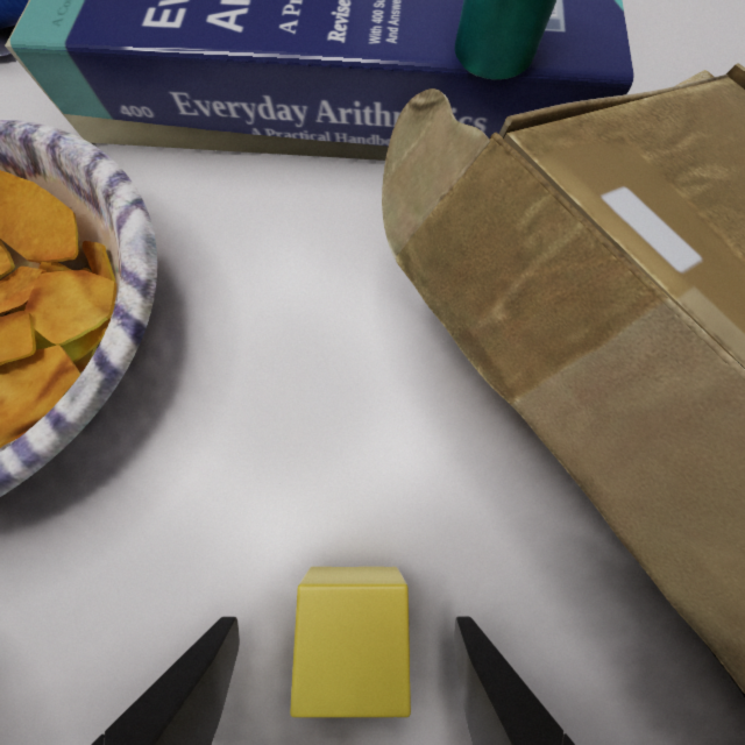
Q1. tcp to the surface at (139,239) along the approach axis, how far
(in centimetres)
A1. 4.7 centimetres along the approach axis.

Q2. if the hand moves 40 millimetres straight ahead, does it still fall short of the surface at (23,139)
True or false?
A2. True

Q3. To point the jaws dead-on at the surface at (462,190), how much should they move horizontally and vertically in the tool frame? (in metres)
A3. Shift 0.030 metres to the right and 0.117 metres up.

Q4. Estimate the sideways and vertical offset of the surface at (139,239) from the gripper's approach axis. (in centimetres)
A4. Aligning the claw with the surface at (139,239) in the gripper's own frame takes 7.1 centimetres to the left and 10.9 centimetres up.

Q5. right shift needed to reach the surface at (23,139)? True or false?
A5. False

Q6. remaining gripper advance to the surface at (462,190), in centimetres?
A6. 1.7 centimetres forward.

